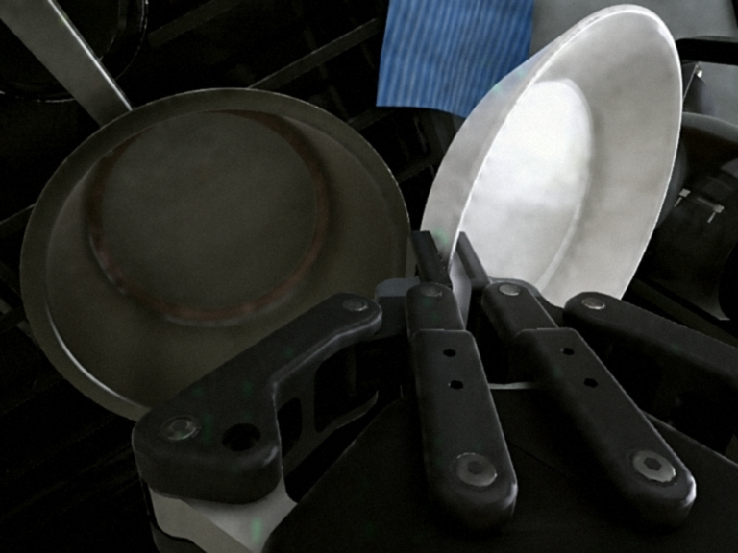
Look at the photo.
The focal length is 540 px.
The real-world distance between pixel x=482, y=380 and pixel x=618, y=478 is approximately 2.5 cm.
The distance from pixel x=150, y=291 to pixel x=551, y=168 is 26.7 cm.
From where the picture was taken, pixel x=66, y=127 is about 36.2 cm away.
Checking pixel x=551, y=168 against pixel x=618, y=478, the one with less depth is pixel x=618, y=478.
